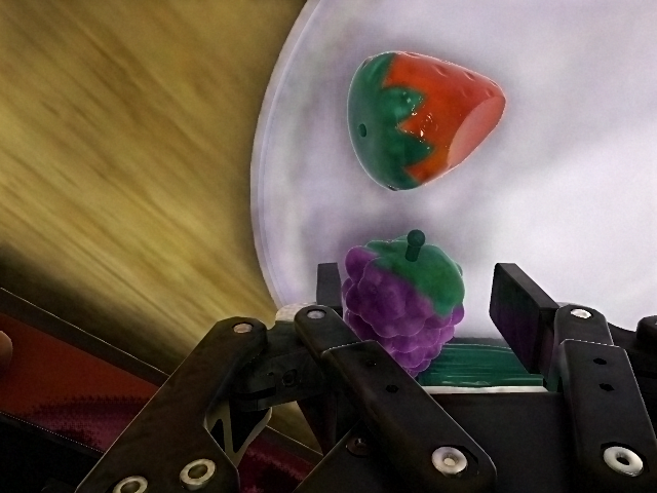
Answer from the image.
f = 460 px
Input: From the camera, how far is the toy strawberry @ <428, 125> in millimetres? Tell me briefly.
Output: 132mm.
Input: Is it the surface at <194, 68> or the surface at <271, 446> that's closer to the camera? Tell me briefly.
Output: Should be the surface at <194, 68>.
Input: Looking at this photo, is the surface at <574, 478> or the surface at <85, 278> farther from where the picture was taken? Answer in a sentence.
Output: The farther one is the surface at <85, 278>.
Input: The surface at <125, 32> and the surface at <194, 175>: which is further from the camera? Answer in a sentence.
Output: I think the surface at <194, 175>.
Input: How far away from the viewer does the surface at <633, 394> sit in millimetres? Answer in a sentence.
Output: It's 83mm away.
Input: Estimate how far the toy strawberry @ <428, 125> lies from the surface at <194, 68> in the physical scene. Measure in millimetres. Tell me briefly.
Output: 90mm or so.
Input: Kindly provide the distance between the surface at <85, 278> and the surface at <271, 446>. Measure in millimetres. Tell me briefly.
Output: ~116mm
